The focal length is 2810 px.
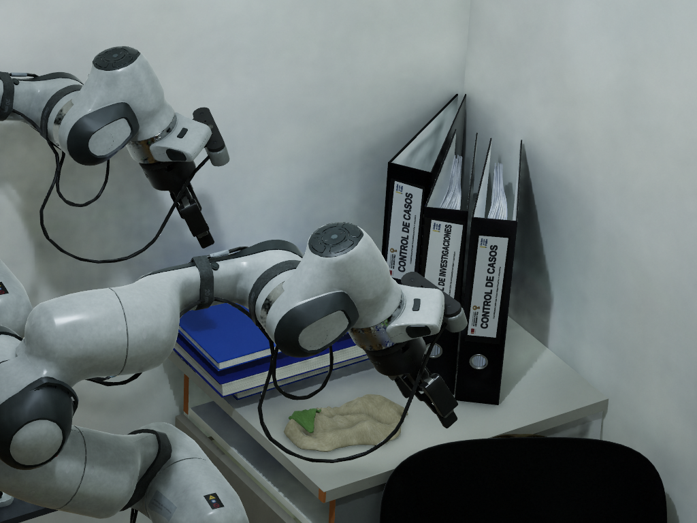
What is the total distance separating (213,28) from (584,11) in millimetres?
591

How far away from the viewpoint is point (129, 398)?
4.751 m

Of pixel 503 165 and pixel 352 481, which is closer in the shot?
pixel 352 481

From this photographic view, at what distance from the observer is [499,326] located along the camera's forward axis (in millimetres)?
4550

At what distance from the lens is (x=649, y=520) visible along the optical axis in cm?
448.6

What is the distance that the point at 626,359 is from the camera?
4591mm

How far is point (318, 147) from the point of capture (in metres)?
4.721

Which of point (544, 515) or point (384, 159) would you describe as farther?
point (384, 159)

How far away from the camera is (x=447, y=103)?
15.742 feet

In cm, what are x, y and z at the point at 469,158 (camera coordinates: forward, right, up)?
(487.0, 21.0, 17.8)

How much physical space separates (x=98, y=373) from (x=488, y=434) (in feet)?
3.947

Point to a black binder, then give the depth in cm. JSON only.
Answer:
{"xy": [485, 376], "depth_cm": 460.2}

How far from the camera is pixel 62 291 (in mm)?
4572

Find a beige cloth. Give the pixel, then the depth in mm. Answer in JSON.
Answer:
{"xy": [348, 428], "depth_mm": 4517}

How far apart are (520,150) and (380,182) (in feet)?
0.944

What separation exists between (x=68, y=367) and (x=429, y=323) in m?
0.489

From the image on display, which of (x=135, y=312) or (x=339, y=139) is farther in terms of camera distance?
(x=339, y=139)

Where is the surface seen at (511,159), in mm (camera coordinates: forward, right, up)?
(4755, 275, 173)

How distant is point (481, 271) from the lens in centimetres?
450.4
